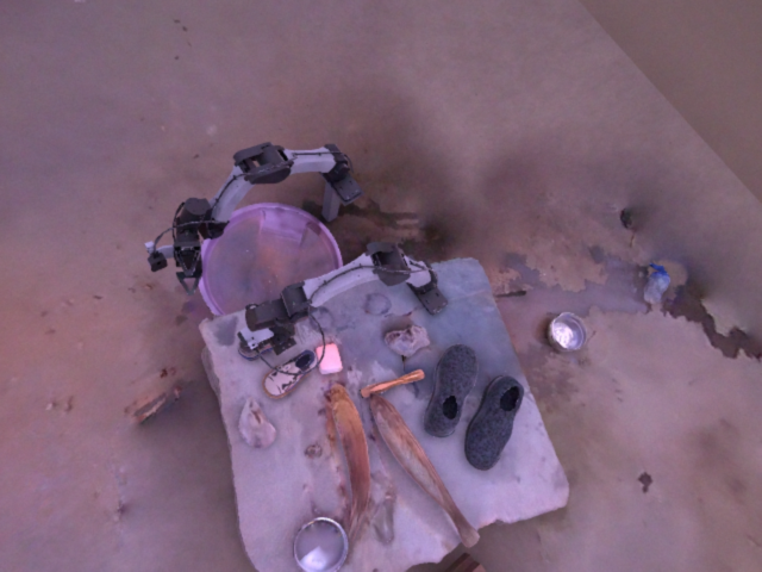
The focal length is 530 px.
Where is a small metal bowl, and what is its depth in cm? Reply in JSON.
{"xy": [324, 553], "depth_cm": 141.0}
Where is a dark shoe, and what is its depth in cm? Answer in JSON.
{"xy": [493, 403], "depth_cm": 152.3}
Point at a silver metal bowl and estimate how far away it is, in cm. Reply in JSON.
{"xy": [569, 337], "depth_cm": 208.6}
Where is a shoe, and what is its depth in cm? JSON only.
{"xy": [464, 362], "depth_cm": 156.3}
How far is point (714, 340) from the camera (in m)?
2.203
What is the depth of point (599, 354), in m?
2.091
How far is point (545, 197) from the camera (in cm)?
227.2
